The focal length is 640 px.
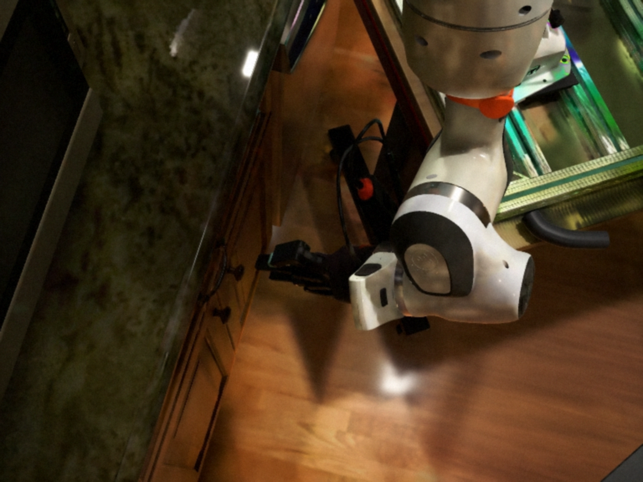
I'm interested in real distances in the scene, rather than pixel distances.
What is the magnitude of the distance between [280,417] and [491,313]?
1036 mm

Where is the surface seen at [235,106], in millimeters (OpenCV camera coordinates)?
(-115, -180, 860)

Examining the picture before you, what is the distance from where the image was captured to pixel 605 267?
1.812 metres

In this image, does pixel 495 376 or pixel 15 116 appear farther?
pixel 495 376

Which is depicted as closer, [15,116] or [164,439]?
[15,116]

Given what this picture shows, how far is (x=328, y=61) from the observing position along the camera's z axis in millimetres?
1799

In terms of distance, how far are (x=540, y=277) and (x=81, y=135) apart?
137.6 cm

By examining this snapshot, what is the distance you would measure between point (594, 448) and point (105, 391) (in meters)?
1.354

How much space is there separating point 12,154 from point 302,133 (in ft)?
3.386

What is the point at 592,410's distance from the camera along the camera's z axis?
65.64 inches

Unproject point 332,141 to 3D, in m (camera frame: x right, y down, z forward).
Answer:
(0.030, -0.266, 1.724)

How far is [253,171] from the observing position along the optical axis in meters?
1.072

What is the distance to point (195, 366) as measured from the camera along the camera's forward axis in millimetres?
1034

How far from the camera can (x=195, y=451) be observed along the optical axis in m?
1.300

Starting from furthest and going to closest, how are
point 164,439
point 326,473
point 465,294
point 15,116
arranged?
point 326,473, point 164,439, point 465,294, point 15,116

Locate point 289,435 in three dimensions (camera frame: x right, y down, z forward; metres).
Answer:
(-0.080, 0.482, 1.594)

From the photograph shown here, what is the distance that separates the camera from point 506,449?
161.7cm

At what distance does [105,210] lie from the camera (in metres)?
0.796

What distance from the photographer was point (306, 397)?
5.345ft

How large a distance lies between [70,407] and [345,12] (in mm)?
1670

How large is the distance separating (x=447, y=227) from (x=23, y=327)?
1.547ft

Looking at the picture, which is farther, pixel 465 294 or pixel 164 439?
pixel 164 439

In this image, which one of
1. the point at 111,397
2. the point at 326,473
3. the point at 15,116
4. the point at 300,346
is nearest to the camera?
the point at 15,116
